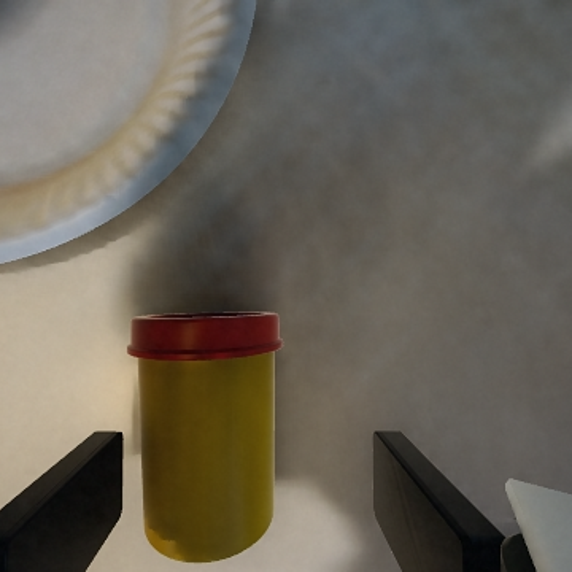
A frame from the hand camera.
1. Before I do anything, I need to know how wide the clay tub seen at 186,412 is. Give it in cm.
3.4 centimetres or so.
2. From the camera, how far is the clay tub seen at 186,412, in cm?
Somewhere near 7.4 centimetres.
